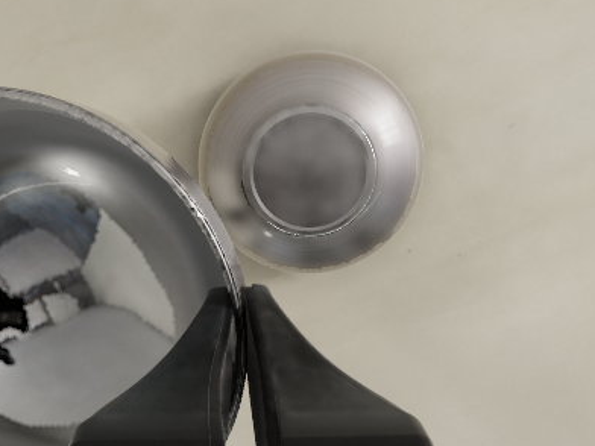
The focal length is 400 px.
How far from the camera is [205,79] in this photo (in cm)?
25.1

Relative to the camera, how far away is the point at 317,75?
201mm

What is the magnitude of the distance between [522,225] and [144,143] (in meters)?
0.253

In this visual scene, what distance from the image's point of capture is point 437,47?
25.1 cm

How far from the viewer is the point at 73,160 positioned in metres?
0.137

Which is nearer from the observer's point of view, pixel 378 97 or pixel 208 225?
pixel 208 225

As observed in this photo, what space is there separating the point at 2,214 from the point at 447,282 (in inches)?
10.21

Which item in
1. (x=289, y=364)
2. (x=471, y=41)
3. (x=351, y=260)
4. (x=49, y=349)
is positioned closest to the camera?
(x=289, y=364)

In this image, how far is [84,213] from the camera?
153 mm

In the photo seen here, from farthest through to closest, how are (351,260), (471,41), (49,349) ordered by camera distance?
(471,41) → (351,260) → (49,349)

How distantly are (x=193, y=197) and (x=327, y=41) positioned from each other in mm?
191

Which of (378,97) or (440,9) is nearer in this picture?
(378,97)

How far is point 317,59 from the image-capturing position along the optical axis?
205 mm

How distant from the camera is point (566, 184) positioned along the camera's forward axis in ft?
0.889

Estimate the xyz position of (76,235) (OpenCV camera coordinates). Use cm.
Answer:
(-9.6, 0.5, 15.7)

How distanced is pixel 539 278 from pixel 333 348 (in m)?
0.140

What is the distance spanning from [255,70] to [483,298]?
20.8cm

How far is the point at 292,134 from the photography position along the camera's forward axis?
19.6 centimetres

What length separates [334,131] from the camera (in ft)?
0.645

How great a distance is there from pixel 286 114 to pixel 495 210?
158 millimetres

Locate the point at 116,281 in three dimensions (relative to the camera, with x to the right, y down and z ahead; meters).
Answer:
(-0.081, 0.025, 0.164)

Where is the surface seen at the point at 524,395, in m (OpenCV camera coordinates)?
(0.148, 0.115, 0.302)
